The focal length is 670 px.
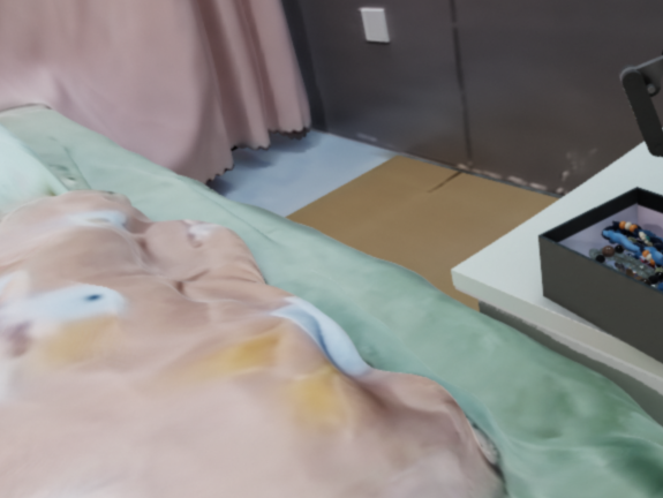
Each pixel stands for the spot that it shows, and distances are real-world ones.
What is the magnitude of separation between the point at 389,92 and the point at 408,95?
0.08 m

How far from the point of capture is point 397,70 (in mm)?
1796

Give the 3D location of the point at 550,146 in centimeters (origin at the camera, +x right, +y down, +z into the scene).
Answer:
(48.8, -23.1, 151.4)

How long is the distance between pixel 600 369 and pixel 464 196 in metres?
1.13

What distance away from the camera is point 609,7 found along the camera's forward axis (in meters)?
1.25

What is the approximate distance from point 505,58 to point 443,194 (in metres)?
0.36

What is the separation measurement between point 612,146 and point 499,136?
293 millimetres

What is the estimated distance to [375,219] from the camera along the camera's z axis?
5.394 feet

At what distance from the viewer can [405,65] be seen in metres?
1.76

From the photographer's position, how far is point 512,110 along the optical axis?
154.8 centimetres

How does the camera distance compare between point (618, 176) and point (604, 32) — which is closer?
point (618, 176)

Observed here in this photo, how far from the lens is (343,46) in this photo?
193.1 centimetres

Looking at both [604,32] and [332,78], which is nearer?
[604,32]

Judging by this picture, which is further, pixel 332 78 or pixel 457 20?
pixel 332 78

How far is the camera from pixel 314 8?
6.403ft

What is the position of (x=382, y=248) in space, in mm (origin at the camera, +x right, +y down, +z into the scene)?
(114, -5, 1523)

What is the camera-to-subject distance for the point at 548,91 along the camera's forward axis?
1446 millimetres
